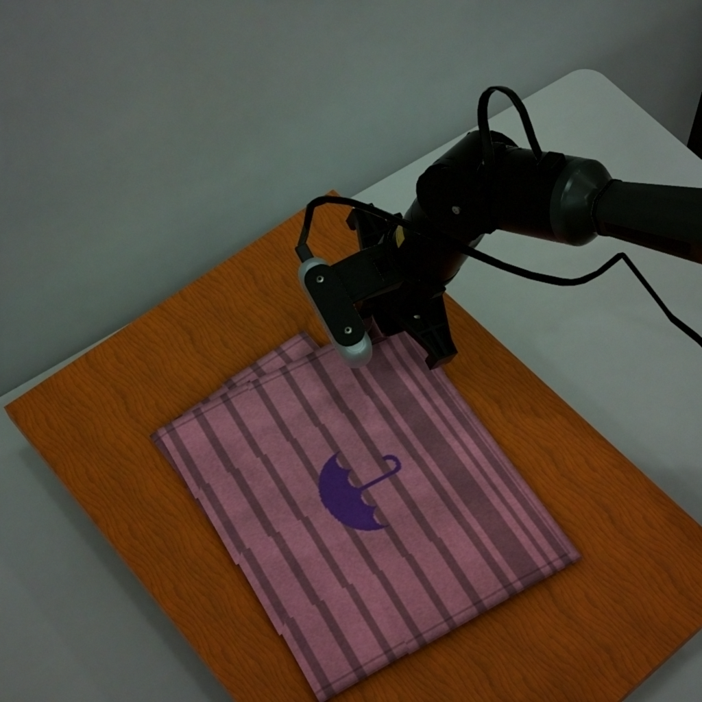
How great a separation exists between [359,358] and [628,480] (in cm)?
25.0

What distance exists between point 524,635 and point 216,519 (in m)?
0.254

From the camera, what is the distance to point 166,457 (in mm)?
1031

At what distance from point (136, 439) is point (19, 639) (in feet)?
0.644

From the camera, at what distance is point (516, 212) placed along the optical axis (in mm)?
821

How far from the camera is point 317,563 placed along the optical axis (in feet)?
3.172

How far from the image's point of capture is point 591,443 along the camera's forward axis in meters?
1.026

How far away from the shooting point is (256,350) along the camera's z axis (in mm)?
1086

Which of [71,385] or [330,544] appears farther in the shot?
[71,385]

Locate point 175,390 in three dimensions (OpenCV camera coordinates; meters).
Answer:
(-0.149, 0.033, 1.068)

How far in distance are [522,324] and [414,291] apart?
0.274 meters

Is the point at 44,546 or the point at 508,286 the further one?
the point at 508,286

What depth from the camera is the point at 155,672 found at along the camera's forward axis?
1037 mm

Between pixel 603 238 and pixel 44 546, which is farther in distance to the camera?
pixel 603 238

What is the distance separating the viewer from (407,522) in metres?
0.980

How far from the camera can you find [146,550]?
989 millimetres

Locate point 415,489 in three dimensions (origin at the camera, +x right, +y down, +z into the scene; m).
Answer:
(0.051, 0.109, 0.995)
